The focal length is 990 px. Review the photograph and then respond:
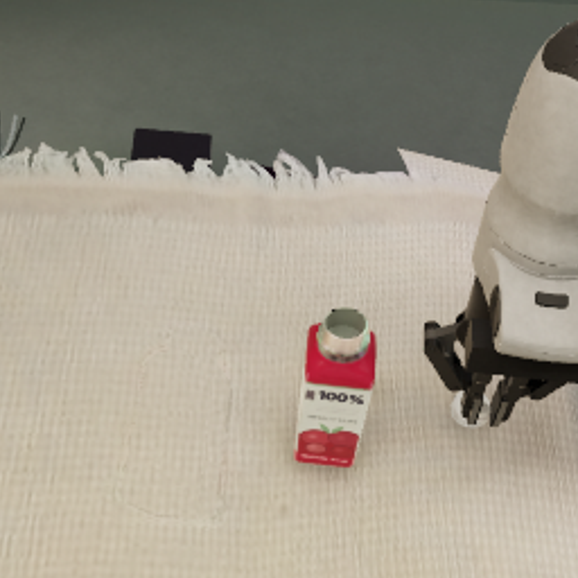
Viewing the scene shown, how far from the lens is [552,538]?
0.868m

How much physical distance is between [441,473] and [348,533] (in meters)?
0.110

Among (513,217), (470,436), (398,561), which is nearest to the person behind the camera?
(513,217)

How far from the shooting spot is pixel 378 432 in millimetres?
929

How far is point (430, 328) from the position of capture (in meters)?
0.731

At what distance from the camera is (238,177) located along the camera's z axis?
1134 millimetres

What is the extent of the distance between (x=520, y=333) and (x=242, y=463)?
1.243ft

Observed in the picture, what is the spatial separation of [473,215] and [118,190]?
39.1 centimetres

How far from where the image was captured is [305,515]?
87.0 cm

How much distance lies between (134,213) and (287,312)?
0.204 metres

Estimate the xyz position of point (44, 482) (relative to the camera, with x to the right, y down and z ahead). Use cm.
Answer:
(-21.3, 16.9, 87.7)

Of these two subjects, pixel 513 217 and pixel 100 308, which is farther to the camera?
pixel 100 308

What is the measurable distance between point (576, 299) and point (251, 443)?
399mm

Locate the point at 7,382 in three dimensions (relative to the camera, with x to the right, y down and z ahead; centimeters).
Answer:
(-25.8, 8.8, 94.0)

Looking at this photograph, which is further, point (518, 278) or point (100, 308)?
point (100, 308)

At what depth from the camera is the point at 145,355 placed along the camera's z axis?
0.968 m

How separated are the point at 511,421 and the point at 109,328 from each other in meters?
0.403

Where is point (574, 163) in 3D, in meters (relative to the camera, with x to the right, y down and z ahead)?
(0.160, -0.071, 0.550)

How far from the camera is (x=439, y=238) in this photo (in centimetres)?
109.3

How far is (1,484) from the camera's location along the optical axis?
87.4 cm

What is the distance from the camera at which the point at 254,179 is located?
3.717ft

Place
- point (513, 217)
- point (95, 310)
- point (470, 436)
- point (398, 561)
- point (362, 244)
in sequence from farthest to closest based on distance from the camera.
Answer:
point (362, 244) → point (95, 310) → point (470, 436) → point (398, 561) → point (513, 217)
